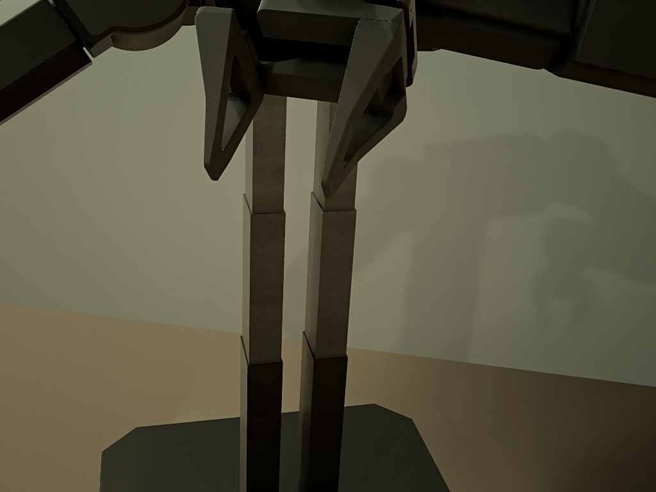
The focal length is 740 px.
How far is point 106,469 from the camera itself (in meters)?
1.317

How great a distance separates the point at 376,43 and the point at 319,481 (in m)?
0.925

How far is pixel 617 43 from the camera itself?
0.449m

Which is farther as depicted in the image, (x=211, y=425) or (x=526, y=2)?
(x=211, y=425)

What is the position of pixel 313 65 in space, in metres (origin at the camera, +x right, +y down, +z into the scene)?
(-0.008, -0.097, 0.394)

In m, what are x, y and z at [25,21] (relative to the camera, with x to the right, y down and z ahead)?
(-0.270, -0.200, 0.658)

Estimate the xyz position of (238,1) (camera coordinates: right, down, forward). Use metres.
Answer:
(-0.046, -0.127, 0.383)

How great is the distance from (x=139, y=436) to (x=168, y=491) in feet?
0.538

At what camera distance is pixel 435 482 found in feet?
4.374

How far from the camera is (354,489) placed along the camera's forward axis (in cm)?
130.5

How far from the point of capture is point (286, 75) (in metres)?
0.394

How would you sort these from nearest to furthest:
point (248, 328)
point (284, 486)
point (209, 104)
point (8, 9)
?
point (209, 104), point (8, 9), point (248, 328), point (284, 486)

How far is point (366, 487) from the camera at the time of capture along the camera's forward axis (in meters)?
1.312

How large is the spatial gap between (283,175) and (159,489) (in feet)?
2.191

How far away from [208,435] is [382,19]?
120.3cm

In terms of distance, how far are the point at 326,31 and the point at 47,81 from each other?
0.423 metres

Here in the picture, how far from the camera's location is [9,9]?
0.662m

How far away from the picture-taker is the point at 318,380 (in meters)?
1.060

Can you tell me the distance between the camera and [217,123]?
350 millimetres

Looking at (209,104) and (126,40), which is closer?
(209,104)

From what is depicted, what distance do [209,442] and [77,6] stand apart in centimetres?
94.6

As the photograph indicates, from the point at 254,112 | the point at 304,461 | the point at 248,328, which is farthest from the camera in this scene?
the point at 304,461
